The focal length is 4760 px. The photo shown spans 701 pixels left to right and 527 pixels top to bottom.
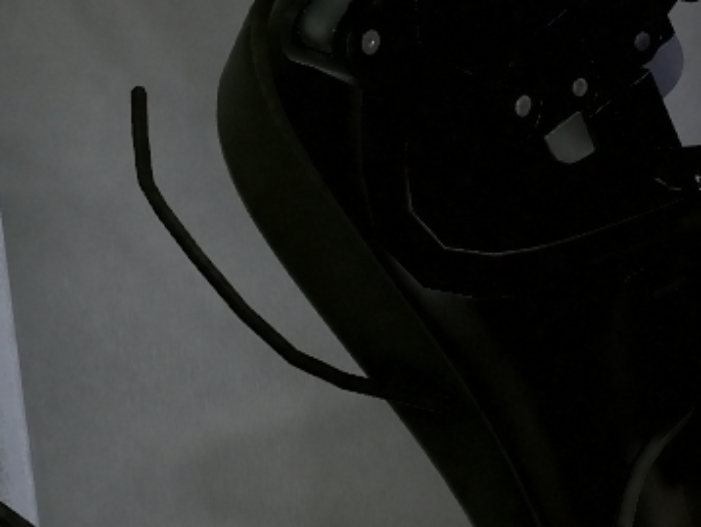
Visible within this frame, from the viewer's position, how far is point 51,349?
82.70 inches

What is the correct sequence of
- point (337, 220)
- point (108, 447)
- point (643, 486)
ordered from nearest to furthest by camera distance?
point (643, 486) → point (337, 220) → point (108, 447)

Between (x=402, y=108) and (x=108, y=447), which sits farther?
(x=108, y=447)

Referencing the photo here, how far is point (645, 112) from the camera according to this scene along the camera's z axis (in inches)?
43.76

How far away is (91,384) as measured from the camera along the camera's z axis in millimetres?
2106

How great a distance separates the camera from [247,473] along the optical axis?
2120mm

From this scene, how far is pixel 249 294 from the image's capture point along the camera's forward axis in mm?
2095

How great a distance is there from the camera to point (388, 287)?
1.124m

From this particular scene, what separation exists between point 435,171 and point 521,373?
8.1 centimetres

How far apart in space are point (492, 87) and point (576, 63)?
26 millimetres

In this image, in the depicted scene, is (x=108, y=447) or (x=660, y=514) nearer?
(x=660, y=514)

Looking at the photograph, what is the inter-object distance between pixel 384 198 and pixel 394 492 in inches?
41.16

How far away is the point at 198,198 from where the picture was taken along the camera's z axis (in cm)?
208.0

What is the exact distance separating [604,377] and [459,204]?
0.092 m

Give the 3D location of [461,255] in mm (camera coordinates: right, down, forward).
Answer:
(25, -2, 1075)

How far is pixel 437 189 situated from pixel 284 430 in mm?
981

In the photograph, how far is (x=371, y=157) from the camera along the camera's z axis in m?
1.090

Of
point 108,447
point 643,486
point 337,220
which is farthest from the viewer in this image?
point 108,447

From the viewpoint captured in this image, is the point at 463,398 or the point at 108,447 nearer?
the point at 463,398

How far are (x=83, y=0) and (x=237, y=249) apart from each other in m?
0.131

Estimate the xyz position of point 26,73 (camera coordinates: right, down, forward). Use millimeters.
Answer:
(-140, -82, 2061)

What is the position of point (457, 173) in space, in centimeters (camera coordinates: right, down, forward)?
(2.6, -2.2, 114.4)

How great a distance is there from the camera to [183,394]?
2.108 metres
